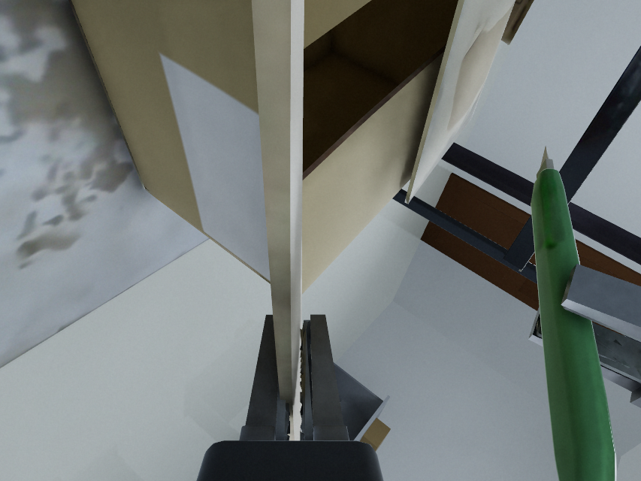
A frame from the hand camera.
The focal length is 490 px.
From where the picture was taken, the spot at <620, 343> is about 18.8 cm away.
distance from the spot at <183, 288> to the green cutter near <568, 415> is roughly 188.5 cm
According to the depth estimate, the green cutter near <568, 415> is 15.7 cm from the camera.
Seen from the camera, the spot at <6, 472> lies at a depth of 163.6 cm.
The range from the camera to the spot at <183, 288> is 193.1 cm.
